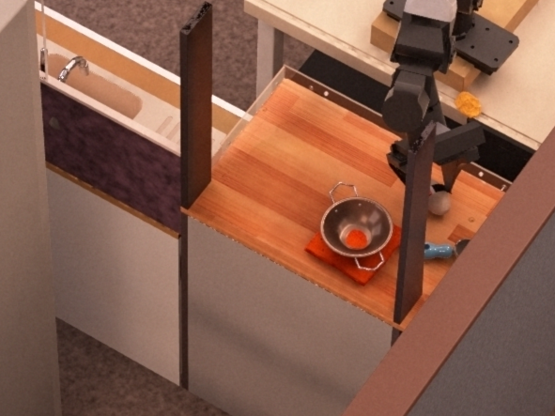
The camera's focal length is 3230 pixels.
Q: distance the surface at (372,97) and the silver metal container at (353,214)
Report lengths in metres. Return JSON.
A: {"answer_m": 0.65}
Q: hey which is further back, the surface at (218,10) or the surface at (368,242)
Return JSON.
A: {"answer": "surface at (218,10)"}
Q: Tell me if the silver metal container at (353,214) is nearer to the camera than 2.7 m. Return JSON.
A: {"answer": false}
Q: Distance of the surface at (176,252) from the lens, in metres? Return JSON.
A: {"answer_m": 4.64}
Q: What's the depth of the surface at (372,97) in this frame, in metres? Return JSON.
A: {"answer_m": 5.13}
Q: Estimate the camera's range to the surface at (154,23). Report lengths in metres. Return JSON.
A: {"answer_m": 5.33}
